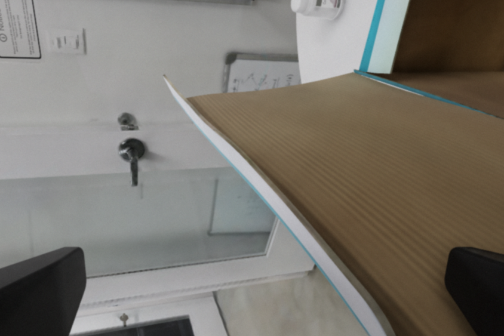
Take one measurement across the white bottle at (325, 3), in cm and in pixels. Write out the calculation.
Real size ≈ 7.9 cm
Endpoints: (290, 3), (345, 3)
Size in the image = 345 - 290 = 55 px
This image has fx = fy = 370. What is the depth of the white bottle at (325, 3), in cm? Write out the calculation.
Distance from the camera = focal length * real size / size in the image = 370 * 7.9 / 55 = 53.1 cm
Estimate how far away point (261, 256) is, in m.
1.88
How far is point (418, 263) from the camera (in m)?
0.10
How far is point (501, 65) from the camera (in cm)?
33.8
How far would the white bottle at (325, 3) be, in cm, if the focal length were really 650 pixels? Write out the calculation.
Distance from the camera = focal length * real size / size in the image = 650 * 7.9 / 55 = 93.4 cm
